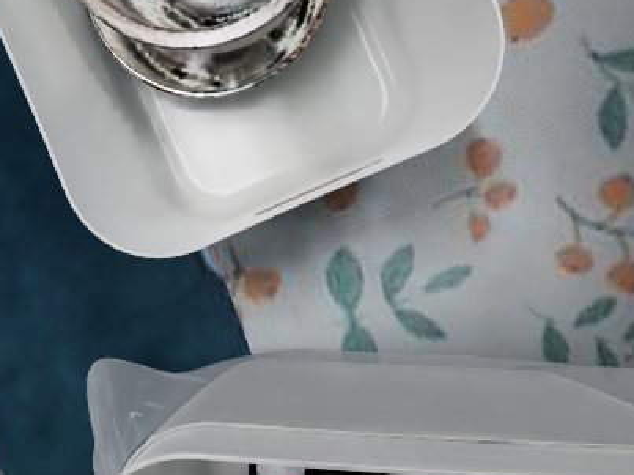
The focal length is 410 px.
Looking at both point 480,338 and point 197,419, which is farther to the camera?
point 480,338

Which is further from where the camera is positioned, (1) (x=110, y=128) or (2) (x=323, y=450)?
(1) (x=110, y=128)

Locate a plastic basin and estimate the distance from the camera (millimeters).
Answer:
(468, 438), 146 millimeters

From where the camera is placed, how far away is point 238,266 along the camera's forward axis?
241mm

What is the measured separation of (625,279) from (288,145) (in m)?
0.202

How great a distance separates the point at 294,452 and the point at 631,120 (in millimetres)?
246

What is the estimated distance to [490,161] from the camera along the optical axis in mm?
239

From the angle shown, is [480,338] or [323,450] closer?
[323,450]

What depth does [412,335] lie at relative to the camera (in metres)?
0.243

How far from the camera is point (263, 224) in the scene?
0.787 feet

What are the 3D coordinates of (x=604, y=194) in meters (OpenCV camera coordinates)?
(0.156, -0.023, 0.240)

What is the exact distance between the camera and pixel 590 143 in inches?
9.43

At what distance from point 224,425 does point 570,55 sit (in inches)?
10.08

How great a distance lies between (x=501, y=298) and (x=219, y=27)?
0.203 meters

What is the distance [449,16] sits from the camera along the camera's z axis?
0.170 m

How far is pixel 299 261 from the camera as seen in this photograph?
0.241 metres

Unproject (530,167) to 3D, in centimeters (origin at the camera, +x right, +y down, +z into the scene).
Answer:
(11.7, -3.8, 24.0)

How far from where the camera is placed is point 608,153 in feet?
0.787
